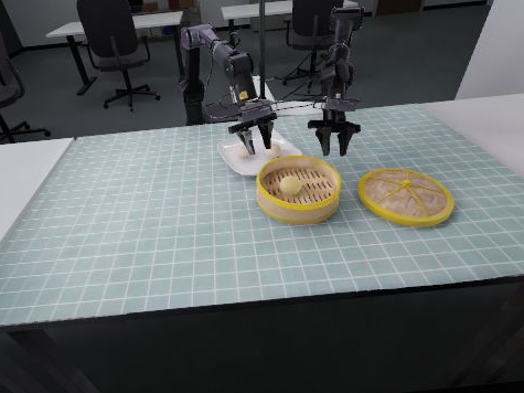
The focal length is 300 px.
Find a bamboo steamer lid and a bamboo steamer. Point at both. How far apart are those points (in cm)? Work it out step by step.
Bamboo steamer lid: pixel (406, 190), depth ≈ 76.8 cm
Bamboo steamer: pixel (322, 170), depth ≈ 86.1 cm
Offset across the image ≈ 19.2 cm
Depth offset = 86.1 - 76.8 = 9.3 cm
Distance = √(offset across the image² + depth offset²) = √(19.2² + 9.3²) = 21.3 cm
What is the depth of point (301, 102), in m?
1.40
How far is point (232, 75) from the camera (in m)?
0.76
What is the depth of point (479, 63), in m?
1.79
